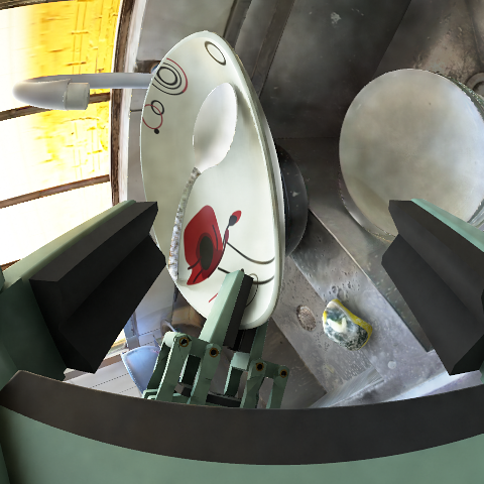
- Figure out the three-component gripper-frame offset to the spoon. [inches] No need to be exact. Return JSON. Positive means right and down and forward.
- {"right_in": -1, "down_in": -1, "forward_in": 4}
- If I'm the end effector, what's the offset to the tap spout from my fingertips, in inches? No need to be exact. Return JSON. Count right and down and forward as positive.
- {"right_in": -7, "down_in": -3, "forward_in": 4}
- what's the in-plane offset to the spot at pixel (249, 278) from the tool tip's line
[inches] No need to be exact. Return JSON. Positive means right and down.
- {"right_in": -1, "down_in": 3}
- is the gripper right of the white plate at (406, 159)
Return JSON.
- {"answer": false}
